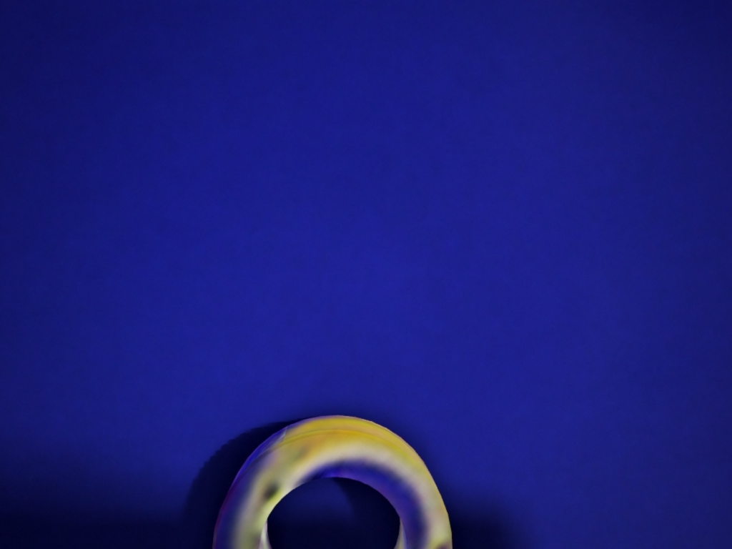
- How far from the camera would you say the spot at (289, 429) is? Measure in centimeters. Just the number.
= 11.0
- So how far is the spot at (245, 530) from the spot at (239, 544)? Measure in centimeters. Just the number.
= 0.3
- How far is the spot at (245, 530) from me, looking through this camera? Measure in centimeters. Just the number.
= 10.2
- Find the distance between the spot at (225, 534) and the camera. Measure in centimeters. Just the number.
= 10.2
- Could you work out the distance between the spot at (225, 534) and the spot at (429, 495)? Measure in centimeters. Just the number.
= 3.6
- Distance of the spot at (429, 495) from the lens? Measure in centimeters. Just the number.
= 10.4
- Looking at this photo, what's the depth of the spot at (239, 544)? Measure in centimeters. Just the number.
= 10.2
